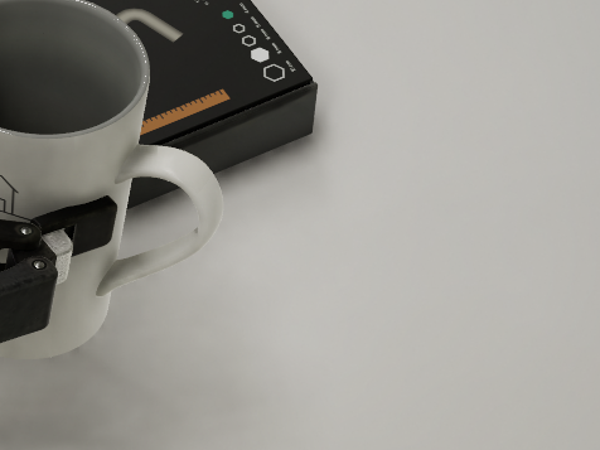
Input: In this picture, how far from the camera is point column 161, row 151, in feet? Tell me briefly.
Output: 4.4 ft, roughly.
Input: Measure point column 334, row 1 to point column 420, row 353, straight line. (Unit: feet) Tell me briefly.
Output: Approximately 0.7 ft.
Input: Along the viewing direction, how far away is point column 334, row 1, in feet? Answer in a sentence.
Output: The camera is 5.3 ft from point column 334, row 1.
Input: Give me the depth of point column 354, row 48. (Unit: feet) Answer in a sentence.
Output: It's about 5.2 ft away.
